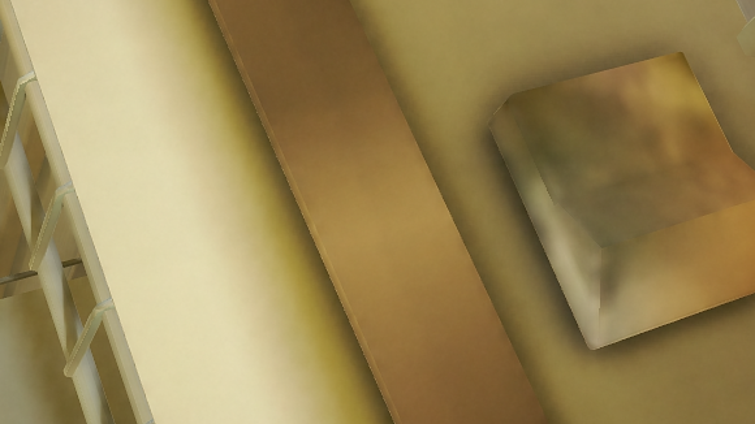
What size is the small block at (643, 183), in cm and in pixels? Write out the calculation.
Actual span ≈ 5.7 cm
Edges: (594, 73), (701, 311)
Span in pixels = √((701 - 594)² + (311 - 73)²) = 261 px
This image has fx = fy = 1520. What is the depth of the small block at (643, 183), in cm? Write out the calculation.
Distance = focal length · actual span / span in pixels = 1520 · 5.7 / 261 = 33.2 cm
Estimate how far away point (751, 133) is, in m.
0.364
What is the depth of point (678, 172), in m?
0.334
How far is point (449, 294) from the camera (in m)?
0.312
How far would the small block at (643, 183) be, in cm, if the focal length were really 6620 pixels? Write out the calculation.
Distance = focal length · actual span / span in pixels = 6620 · 5.7 / 261 = 144.6 cm
